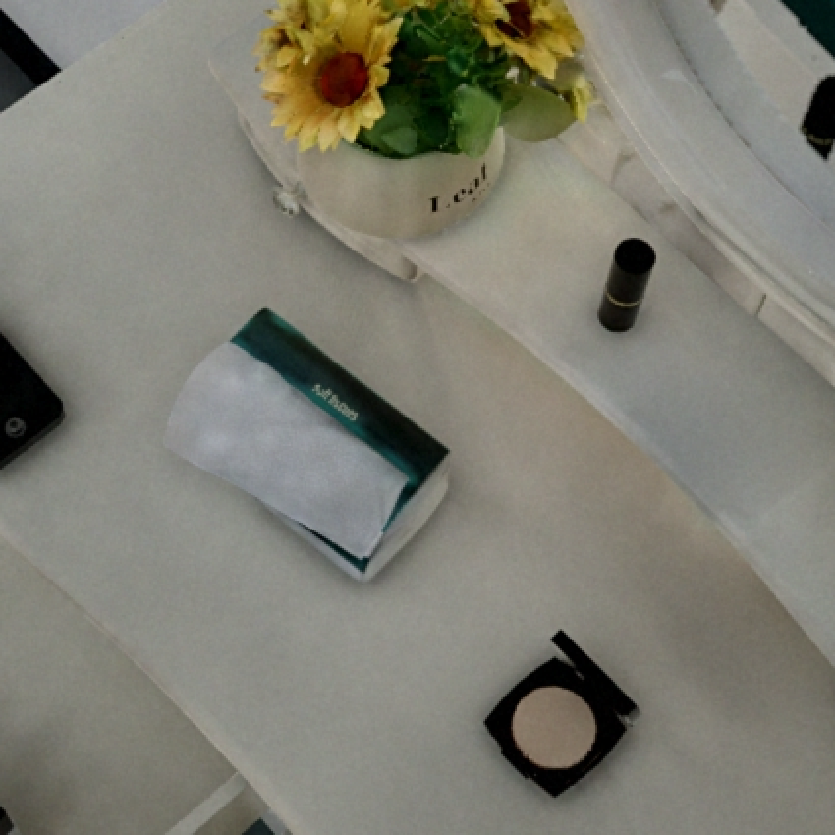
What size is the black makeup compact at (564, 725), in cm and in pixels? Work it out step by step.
Actual span ≈ 6.7 cm
Edges: (520, 681), (600, 761)
Apparent span = √((600 - 520)² + (761 - 681)²) = 113 px
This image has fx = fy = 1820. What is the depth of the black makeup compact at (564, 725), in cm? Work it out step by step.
Depth = focal length · actual span / apparent span = 1820 · 6.7 / 113 = 107.9 cm
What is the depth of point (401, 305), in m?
1.23
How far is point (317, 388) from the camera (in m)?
1.12
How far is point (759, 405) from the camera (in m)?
1.09
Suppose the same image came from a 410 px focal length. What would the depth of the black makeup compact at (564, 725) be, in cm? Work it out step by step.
Depth = focal length · actual span / apparent span = 410 · 6.7 / 113 = 24.3 cm
